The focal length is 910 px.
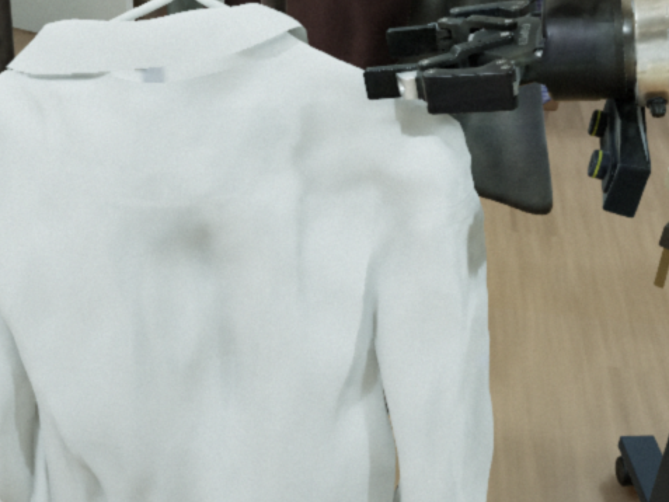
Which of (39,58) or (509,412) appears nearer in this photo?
(39,58)

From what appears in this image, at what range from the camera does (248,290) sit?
75.0cm

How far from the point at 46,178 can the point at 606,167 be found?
1.403 ft

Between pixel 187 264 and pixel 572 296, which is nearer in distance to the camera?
pixel 187 264

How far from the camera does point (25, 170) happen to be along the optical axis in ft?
2.40

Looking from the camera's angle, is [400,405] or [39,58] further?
[400,405]

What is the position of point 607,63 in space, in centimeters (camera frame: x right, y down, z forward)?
(17.2, -11.8, 55.8)

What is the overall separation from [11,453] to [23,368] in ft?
0.38

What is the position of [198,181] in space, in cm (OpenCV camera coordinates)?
(-10.2, -5.3, 68.7)

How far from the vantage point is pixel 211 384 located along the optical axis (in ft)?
2.77

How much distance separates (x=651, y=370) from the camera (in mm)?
2196

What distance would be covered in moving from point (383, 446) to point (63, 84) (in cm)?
42.4

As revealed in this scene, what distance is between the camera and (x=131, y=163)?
0.69 m

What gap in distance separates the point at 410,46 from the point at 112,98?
8.76 inches

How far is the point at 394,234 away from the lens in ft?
2.32

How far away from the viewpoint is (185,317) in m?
0.79

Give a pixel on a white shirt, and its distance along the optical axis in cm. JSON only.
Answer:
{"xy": [89, 300], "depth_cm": 78.4}

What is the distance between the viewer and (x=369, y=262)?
0.72m
